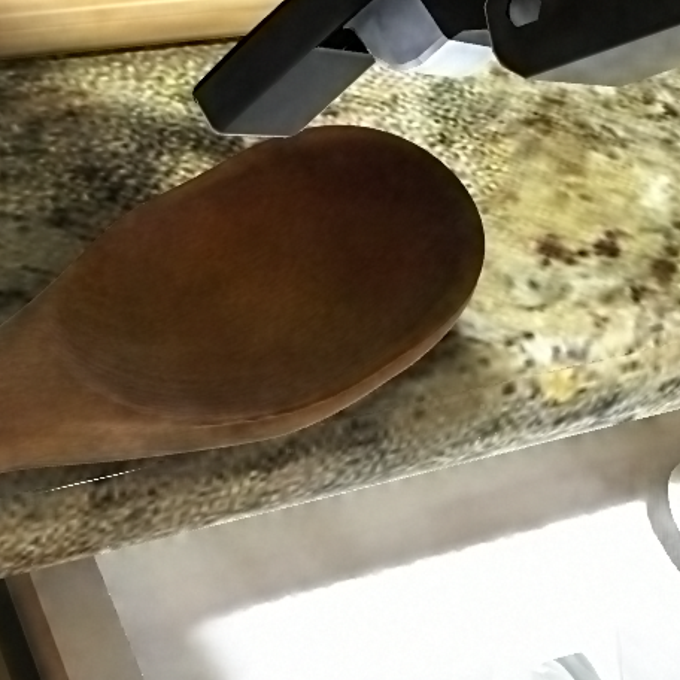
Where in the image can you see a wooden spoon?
(131, 366)

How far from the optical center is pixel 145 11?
15.86 inches

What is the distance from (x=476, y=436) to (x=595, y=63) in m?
0.174

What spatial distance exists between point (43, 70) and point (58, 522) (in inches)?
5.25

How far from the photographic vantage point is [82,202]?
369 mm

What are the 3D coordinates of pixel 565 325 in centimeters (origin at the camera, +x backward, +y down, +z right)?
(-36.9, -0.3, 5.2)

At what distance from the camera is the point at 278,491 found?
1.127 feet

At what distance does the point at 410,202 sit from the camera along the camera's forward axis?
34.4 centimetres

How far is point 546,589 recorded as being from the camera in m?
0.469

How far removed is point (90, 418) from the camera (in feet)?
0.983

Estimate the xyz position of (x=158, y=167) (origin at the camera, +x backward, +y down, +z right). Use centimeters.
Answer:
(-38.2, -4.1, -4.3)

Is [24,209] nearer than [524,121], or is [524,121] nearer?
[24,209]

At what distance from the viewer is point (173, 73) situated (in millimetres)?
409

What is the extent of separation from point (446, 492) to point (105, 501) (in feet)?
0.606

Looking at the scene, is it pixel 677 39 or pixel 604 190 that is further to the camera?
pixel 604 190

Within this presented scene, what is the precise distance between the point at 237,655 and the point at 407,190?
0.153 metres

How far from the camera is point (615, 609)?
46.9 centimetres

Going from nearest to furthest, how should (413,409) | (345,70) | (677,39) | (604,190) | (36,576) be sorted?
(677,39) < (345,70) < (413,409) < (36,576) < (604,190)
